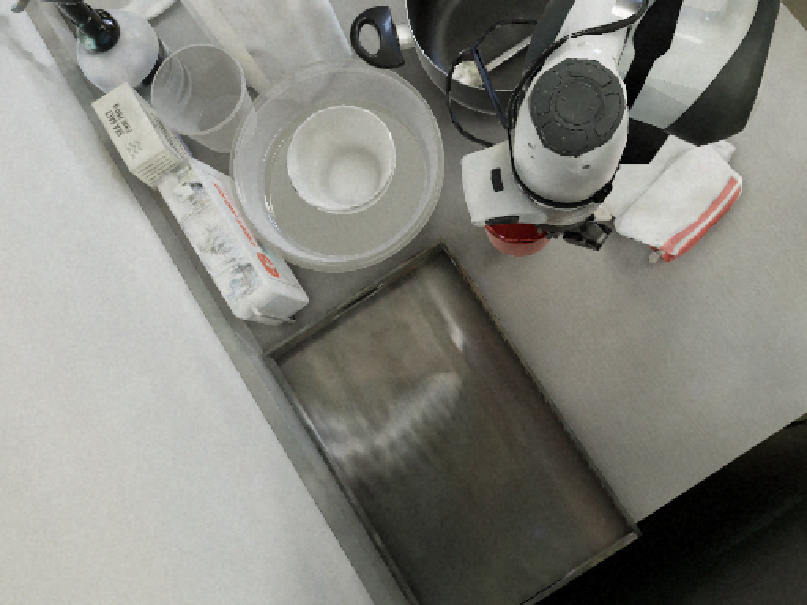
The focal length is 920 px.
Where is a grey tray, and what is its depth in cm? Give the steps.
Pixel: (369, 394)
Edges: (349, 297), (544, 598)
Span in the image = sqrt((544 - 349)^2 + (598 - 297)^2) = 359 px
Real span: about 42.3 cm
Distance from the camera = focal length * real span / span in the image = 920 * 42.3 / 359 = 108.4 cm
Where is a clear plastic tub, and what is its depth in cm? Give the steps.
Pixel: (194, 106)
Edges: (182, 134), (221, 48)
Span in the image = sqrt((221 - 182)^2 + (134 - 48)^2) = 94 px
Real span: about 11.8 cm
Distance from the camera = focal length * real span / span in the image = 920 * 11.8 / 94 = 115.5 cm
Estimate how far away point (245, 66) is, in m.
1.12
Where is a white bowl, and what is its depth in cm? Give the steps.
Pixel: (341, 141)
Edges: (286, 159), (395, 159)
Span in the image = 395 - 286 = 109 px
Real span: about 13.1 cm
Distance from the camera = focal length * real span / span in the image = 920 * 13.1 / 109 = 110.6 cm
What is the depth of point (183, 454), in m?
0.71
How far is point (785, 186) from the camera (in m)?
1.10
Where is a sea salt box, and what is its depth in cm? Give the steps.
Pixel: (155, 142)
Edges: (99, 97), (171, 170)
Span in the image = sqrt((171 - 99)^2 + (170 - 97)^2) = 103 px
Real span: about 11.4 cm
Distance from the camera = focal length * real span / span in the image = 920 * 11.4 / 103 = 101.8 cm
